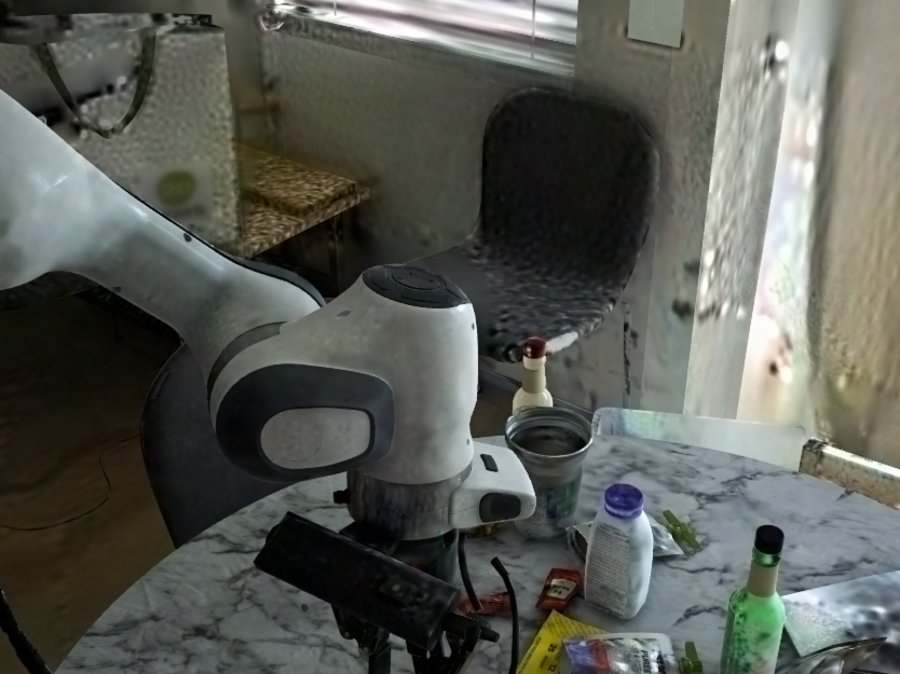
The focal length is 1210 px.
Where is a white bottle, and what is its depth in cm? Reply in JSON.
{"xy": [618, 589], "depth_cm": 119.3}
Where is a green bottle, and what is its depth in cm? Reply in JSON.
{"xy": [748, 622], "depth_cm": 107.5}
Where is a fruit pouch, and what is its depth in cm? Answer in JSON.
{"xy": [621, 654], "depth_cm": 113.7}
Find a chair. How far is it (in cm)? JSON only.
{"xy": [582, 187], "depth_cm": 245.5}
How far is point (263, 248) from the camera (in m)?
2.627
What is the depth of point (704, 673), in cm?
115.1
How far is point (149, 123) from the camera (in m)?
2.428
